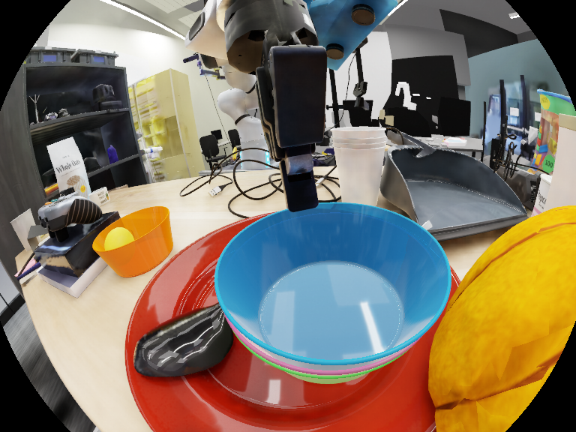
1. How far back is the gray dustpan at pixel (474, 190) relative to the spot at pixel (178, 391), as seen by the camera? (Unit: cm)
20.2 centimetres
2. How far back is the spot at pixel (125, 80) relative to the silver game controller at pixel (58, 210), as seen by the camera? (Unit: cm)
90.9 centimetres
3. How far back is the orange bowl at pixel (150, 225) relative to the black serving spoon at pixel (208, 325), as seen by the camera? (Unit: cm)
15.5 centimetres
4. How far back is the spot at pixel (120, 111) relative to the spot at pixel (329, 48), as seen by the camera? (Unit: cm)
92.3 centimetres
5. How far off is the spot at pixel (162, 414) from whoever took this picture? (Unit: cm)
6.0 centimetres
